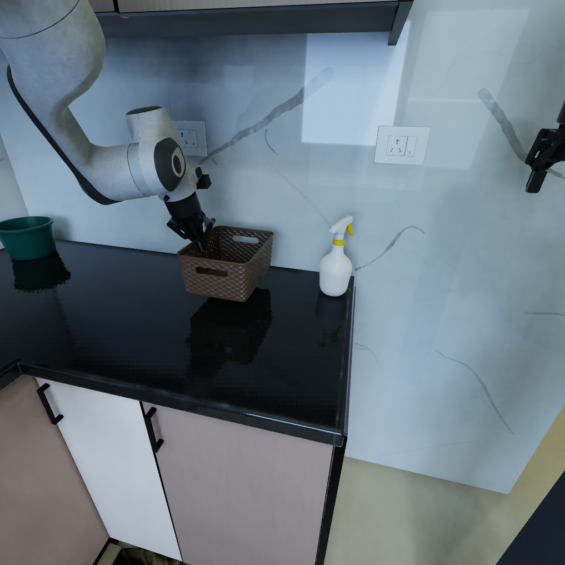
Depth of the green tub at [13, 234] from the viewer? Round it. 38 inches.
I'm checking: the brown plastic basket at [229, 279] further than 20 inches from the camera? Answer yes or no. Yes.
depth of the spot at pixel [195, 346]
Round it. 26 inches.
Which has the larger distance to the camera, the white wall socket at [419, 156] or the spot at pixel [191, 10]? The white wall socket at [419, 156].
